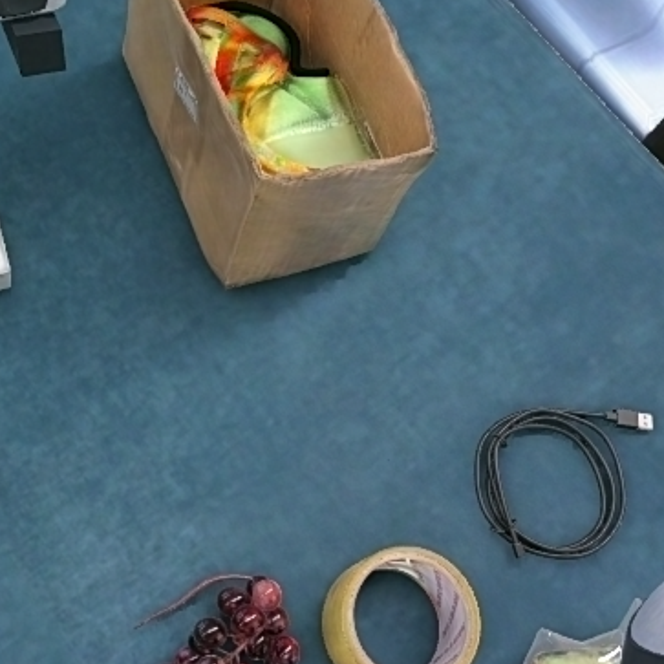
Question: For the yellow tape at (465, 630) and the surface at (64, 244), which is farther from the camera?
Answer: The surface at (64, 244).

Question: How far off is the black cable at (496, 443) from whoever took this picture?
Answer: 67 cm.

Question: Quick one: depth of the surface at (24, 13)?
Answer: 48 cm.

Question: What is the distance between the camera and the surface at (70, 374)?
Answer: 62 cm.

